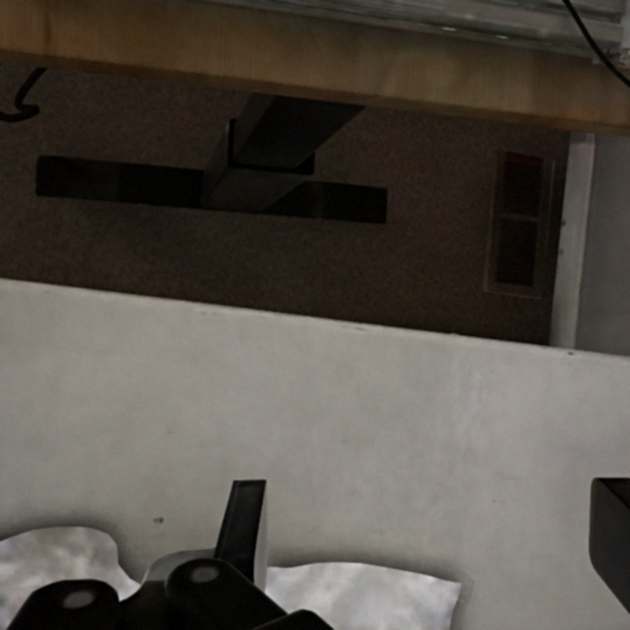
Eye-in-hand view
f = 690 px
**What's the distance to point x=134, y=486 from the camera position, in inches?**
10 in

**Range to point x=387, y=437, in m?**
0.29 m

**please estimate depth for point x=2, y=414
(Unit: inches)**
10 in

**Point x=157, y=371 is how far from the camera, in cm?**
27 cm

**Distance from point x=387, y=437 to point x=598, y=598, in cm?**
13 cm

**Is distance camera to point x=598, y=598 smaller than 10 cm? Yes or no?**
No

